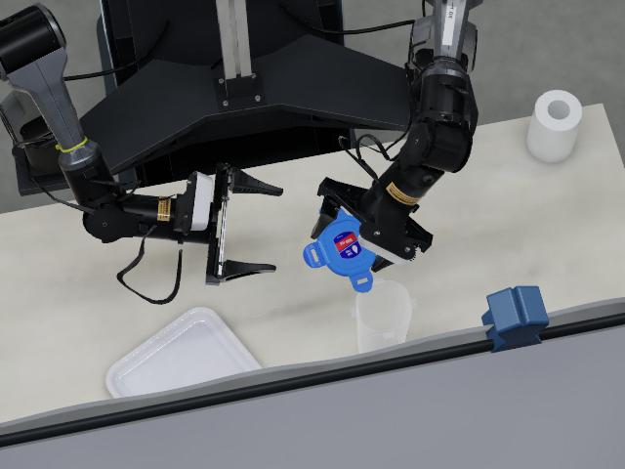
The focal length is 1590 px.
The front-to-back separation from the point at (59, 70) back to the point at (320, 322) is 0.33 m.
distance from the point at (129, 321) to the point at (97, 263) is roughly 0.11 m
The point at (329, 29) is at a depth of 2.51 m.
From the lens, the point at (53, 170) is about 2.37 m away.
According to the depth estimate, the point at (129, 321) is 2.33 m from the camera.
